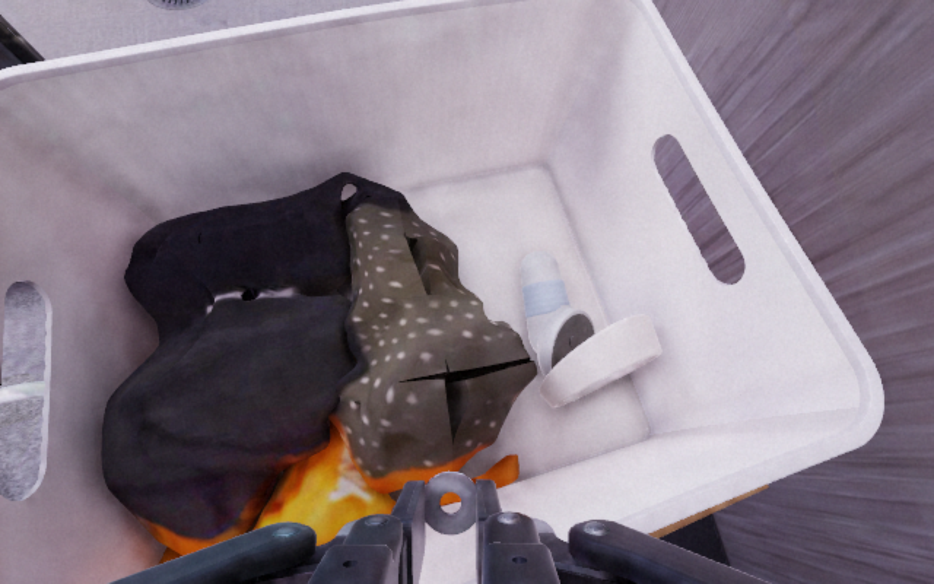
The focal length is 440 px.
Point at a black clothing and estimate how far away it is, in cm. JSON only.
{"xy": [205, 424], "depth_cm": 23.8}
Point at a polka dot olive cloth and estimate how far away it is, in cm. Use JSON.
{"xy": [425, 319], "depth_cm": 25.9}
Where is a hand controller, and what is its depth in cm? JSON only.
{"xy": [556, 332], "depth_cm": 31.9}
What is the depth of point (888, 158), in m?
0.368
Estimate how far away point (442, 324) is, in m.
0.260
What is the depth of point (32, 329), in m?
0.988
